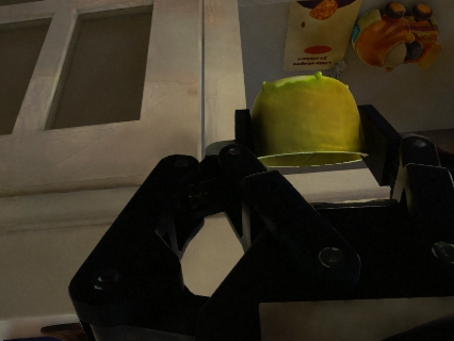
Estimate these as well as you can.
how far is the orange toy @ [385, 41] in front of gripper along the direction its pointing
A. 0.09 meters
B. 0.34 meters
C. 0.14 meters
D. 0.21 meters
B
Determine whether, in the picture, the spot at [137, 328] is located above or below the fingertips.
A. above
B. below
B
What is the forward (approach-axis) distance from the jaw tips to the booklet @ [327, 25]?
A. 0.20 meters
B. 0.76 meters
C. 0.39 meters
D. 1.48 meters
C
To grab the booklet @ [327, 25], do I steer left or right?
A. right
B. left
A
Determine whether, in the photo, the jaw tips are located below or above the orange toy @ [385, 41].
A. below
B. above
A
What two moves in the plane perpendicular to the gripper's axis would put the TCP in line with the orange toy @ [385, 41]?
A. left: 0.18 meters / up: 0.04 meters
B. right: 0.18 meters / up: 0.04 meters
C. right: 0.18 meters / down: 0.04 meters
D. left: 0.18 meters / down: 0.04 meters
C
